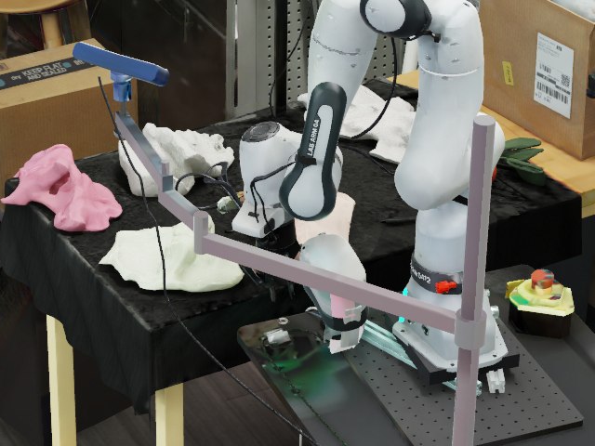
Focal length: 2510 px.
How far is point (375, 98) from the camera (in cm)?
521.7
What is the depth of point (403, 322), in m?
4.475
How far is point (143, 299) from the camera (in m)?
4.599
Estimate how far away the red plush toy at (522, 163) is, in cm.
496.0
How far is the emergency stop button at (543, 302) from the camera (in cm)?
484.3
